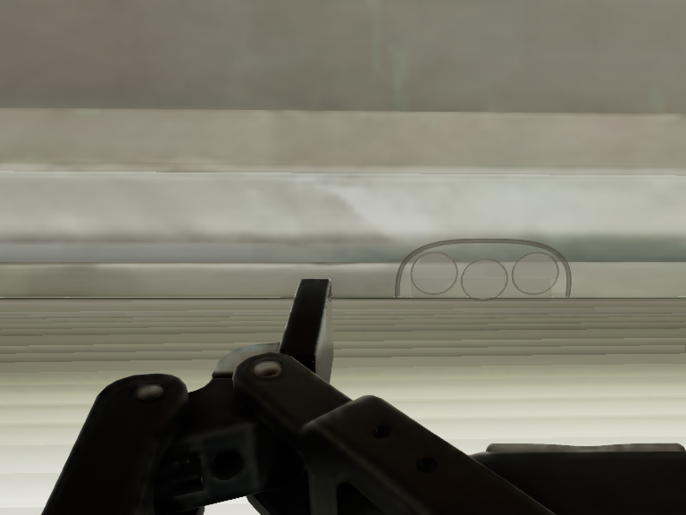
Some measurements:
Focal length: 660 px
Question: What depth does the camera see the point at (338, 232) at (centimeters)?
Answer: About 22.4 centimeters.

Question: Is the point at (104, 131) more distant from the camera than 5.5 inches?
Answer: Yes.

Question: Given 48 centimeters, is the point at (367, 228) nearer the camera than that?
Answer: Yes.

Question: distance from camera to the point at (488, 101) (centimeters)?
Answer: About 26.9 centimeters.

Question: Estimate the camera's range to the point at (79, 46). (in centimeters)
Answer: About 29.1 centimeters.

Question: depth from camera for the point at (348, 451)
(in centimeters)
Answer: About 8.8 centimeters.

